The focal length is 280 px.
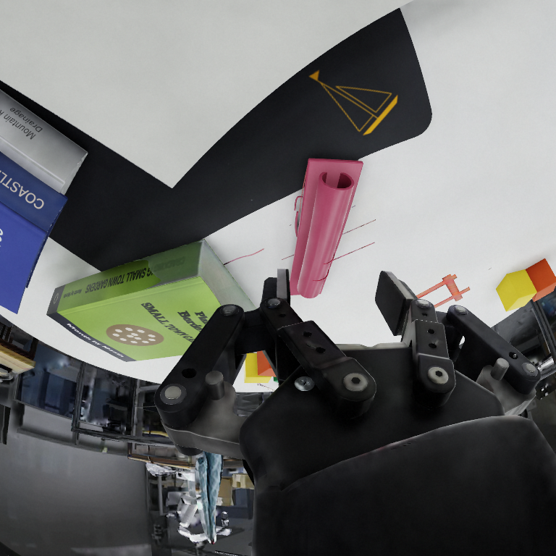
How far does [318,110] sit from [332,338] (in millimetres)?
407

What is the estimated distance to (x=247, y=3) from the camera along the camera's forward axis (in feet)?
0.252

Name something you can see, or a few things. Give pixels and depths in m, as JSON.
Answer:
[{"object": "red cube", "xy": [548, 282], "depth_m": 0.315}, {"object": "yellow cube", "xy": [515, 284], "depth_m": 0.346}, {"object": "white book", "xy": [41, 151], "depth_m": 0.128}, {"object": "green book", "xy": [171, 293], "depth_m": 0.254}]

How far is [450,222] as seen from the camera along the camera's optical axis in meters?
0.264

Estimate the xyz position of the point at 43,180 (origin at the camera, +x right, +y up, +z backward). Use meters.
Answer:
(-0.164, 0.068, -0.138)

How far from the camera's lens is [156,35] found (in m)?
0.083

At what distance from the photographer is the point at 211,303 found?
265 mm

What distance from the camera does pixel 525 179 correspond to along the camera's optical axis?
207 mm

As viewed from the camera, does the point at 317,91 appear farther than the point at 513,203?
No

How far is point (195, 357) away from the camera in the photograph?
8.4cm

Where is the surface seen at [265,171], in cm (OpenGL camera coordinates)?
(-1.0, 8.3, -20.6)

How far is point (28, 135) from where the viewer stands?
0.390 ft

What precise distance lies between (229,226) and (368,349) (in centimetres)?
19.5

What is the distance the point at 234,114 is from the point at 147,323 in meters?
0.257

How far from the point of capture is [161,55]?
0.092 m

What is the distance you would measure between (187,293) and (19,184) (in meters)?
0.176

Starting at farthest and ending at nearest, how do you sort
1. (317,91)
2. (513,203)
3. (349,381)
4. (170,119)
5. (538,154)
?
(513,203), (538,154), (317,91), (170,119), (349,381)

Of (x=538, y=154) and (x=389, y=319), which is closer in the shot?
(x=389, y=319)
